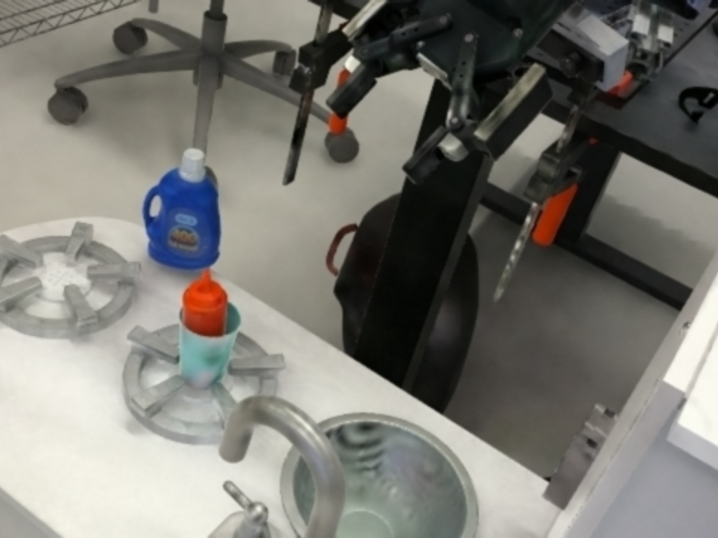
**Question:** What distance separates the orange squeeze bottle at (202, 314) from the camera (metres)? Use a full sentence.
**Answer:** The camera's distance to the orange squeeze bottle at (202, 314) comes out to 0.670 meters.

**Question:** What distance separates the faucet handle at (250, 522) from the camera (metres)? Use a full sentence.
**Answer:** The camera's distance to the faucet handle at (250, 522) comes out to 0.580 meters.

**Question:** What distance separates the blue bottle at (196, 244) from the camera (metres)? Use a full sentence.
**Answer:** The camera's distance to the blue bottle at (196, 244) comes out to 0.823 meters.

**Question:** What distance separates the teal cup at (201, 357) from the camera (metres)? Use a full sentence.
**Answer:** The camera's distance to the teal cup at (201, 357) comes out to 0.694 meters.

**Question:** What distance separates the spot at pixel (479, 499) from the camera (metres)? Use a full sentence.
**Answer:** The camera's distance to the spot at pixel (479, 499) comes out to 0.714 meters.

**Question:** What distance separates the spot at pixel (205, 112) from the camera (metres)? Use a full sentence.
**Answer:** The camera's distance to the spot at pixel (205, 112) comes out to 1.709 meters.

